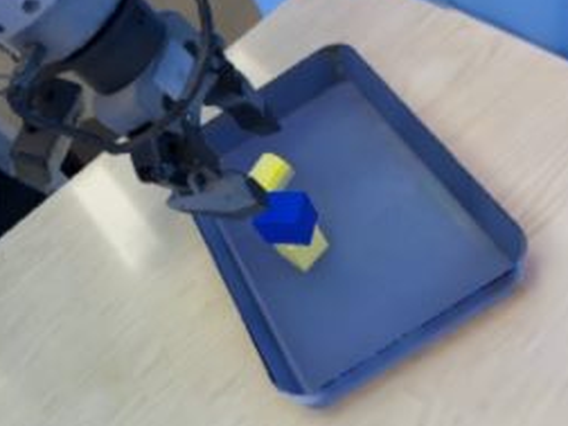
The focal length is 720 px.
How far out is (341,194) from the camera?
57.6 cm

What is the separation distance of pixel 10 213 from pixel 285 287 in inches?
26.57

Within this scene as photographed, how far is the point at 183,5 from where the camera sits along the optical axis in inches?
83.02

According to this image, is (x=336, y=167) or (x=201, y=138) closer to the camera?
(x=201, y=138)

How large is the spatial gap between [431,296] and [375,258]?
53mm

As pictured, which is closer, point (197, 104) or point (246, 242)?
point (197, 104)

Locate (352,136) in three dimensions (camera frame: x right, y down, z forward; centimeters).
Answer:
(5.8, -6.5, 60.5)

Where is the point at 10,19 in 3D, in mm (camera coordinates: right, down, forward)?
(-129, -92, 328)

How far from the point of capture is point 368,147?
0.593m

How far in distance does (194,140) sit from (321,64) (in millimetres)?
259

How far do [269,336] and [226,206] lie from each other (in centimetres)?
13.2

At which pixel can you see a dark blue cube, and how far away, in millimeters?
(285, 208), 509 millimeters

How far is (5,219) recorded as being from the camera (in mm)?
1074

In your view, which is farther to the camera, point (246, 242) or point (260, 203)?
point (246, 242)

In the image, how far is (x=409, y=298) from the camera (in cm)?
50.7

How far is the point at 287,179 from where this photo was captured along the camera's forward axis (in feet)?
1.971

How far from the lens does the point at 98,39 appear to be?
35.4 cm

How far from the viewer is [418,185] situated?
1.821 ft
